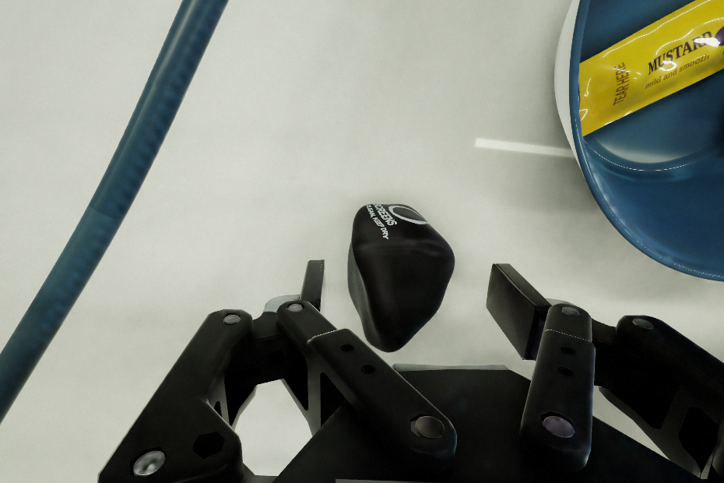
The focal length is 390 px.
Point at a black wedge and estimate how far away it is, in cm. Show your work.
Position in the image: (398, 297)
Edges: (400, 204), (400, 349)
Size in the image = 349 - 204 = 145 px
Actual size: about 6.8 cm
Depth = focal length * actual size / size in the image = 390 * 6.8 / 145 = 18.3 cm
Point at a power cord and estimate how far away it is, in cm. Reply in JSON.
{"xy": [199, 9], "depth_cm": 9.3}
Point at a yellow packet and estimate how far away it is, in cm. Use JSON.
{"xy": [690, 55], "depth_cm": 16.8}
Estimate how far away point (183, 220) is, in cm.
20.6
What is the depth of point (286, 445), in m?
0.263
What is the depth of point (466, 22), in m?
0.175
